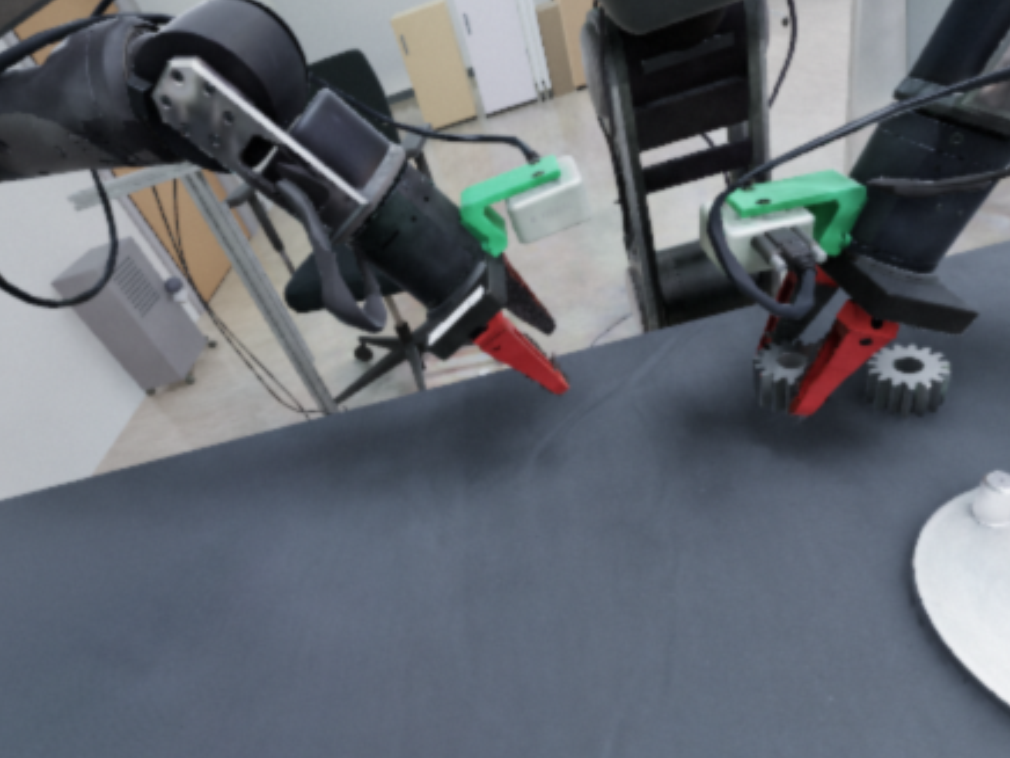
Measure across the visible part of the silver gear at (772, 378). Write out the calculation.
Actual size ≈ 4.3 cm
Edges: (762, 405), (788, 341)
Apparent size = √((788 - 762)² + (405 - 341)²) = 69 px
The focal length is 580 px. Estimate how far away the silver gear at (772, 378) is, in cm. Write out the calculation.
Depth = focal length · actual size / apparent size = 580 · 4.3 / 69 = 36.1 cm
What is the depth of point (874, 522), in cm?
31.1
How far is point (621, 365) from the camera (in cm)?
47.0
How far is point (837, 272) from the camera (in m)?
0.286
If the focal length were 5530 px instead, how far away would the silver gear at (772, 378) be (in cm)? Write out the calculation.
Depth = focal length · actual size / apparent size = 5530 · 4.3 / 69 = 344.6 cm
